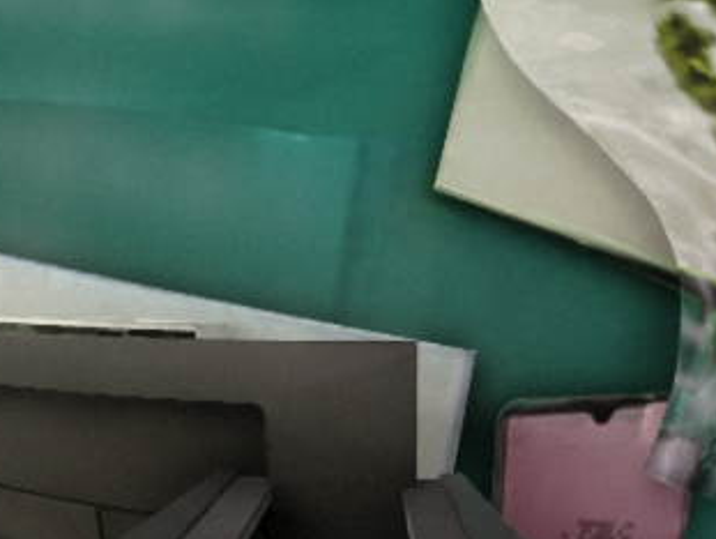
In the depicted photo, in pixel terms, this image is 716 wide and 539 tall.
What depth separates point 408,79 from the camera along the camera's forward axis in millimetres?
164

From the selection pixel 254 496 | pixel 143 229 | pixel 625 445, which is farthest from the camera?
pixel 143 229

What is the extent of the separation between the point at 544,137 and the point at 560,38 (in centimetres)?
3.2

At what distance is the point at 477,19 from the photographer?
15.8 cm

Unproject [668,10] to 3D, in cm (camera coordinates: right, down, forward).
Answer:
(9.7, -8.3, 13.2)

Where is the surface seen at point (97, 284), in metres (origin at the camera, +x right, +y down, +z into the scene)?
(-0.078, 0.004, 0.145)

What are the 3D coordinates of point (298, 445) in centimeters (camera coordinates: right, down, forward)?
(-1.1, 3.3, 9.4)

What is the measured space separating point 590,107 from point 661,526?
0.132 meters

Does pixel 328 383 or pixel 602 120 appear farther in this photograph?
pixel 602 120

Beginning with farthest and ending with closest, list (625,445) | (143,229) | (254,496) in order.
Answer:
(143,229) → (625,445) → (254,496)

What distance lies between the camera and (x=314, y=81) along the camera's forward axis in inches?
6.48

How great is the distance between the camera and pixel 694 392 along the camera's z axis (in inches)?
5.16

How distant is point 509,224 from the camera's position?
15.7 centimetres

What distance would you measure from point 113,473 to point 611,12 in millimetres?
185

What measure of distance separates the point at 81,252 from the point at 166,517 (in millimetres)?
118

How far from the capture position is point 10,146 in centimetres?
16.7

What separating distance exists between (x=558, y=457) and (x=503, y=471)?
1.7cm

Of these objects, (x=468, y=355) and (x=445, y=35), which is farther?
(x=445, y=35)

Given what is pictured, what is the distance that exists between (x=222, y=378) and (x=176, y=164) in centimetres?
9.3

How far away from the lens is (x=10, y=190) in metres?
0.165

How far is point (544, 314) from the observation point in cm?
15.4

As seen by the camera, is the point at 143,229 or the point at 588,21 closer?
the point at 588,21

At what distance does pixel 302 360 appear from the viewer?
9.5 cm
